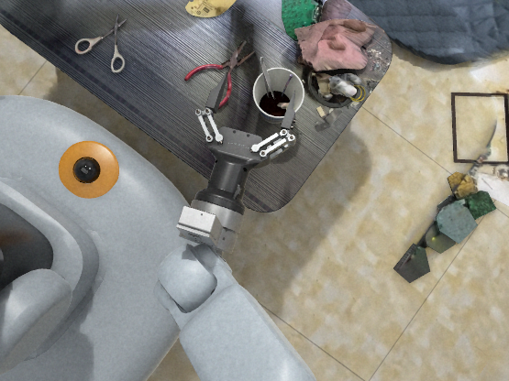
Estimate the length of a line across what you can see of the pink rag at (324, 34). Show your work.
Physical size ≈ 13.2 cm
Edges: (297, 36), (374, 33)
Apparent size = √((374 - 297)² + (36 - 33)²) = 77 px
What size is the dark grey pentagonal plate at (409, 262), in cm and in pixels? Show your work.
Physical size ≈ 7.8 cm
Edges: (404, 278), (425, 251)
Apparent size = √((425 - 404)² + (278 - 251)²) = 34 px
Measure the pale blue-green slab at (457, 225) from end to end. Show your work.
Physical size ≈ 8.7 cm
Edges: (446, 205), (464, 238)
Apparent size = √((464 - 446)² + (238 - 205)²) = 38 px
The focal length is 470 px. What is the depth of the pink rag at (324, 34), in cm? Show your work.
Depth = focal length × physical size / apparent size = 470 × 13.2 / 77 = 80.6 cm
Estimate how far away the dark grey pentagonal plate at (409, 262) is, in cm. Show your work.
Depth = focal length × physical size / apparent size = 470 × 7.8 / 34 = 107.8 cm
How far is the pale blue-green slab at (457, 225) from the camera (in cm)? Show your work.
Depth = focal length × physical size / apparent size = 470 × 8.7 / 38 = 107.6 cm
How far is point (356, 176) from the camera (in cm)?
107.7
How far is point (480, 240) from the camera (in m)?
1.09
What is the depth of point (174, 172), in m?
1.05
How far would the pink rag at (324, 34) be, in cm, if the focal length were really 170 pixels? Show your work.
Depth = focal length × physical size / apparent size = 170 × 13.2 / 77 = 29.1 cm
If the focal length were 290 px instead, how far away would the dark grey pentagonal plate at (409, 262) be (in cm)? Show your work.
Depth = focal length × physical size / apparent size = 290 × 7.8 / 34 = 66.5 cm
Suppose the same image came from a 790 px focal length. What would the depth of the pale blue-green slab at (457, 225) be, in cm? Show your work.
Depth = focal length × physical size / apparent size = 790 × 8.7 / 38 = 180.9 cm
